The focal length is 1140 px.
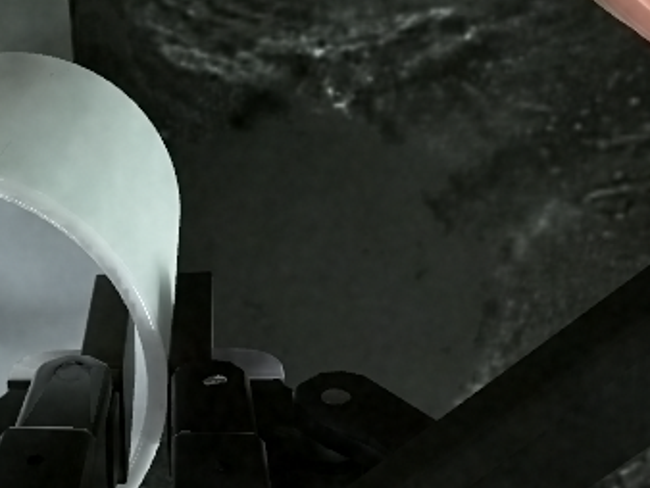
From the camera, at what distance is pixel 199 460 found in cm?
14.5

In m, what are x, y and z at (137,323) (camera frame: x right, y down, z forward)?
(-0.031, 0.013, 0.189)

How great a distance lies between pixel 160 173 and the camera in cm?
24.7

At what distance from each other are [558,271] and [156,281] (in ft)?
0.489

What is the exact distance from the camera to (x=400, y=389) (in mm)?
331

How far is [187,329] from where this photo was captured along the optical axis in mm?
190

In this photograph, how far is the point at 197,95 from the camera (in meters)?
0.291

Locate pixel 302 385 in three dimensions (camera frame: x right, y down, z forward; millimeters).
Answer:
(-3, 21, 171)

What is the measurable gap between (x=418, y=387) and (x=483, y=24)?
0.105 metres

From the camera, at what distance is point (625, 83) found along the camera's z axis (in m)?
0.299

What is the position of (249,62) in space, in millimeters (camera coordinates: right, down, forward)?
(-19, -46, 288)

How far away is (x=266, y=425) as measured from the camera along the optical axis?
0.556ft

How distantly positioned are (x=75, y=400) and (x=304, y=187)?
14.8 cm

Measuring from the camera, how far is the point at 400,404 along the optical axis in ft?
0.552

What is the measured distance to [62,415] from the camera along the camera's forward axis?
16.0cm

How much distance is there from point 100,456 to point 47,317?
0.126 m
